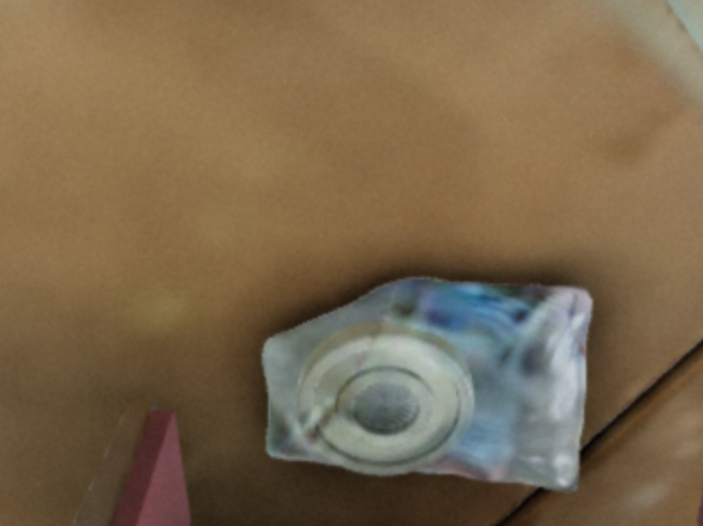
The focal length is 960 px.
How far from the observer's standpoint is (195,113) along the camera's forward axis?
0.525 feet

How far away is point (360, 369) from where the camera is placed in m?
0.17

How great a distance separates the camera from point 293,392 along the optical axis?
18.0cm

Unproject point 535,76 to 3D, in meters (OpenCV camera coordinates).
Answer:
(0.030, -0.030, 0.154)

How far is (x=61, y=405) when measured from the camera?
7.66 inches

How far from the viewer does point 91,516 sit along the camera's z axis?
4.93 inches

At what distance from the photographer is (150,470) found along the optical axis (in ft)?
0.44

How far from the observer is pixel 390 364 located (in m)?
0.17

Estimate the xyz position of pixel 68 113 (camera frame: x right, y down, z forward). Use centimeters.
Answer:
(-4.7, -2.5, 16.1)

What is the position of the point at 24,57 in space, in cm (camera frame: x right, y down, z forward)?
(-5.2, -3.3, 15.6)

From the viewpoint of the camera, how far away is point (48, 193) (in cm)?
16.9

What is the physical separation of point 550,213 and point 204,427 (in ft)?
0.27

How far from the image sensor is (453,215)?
16.8 cm
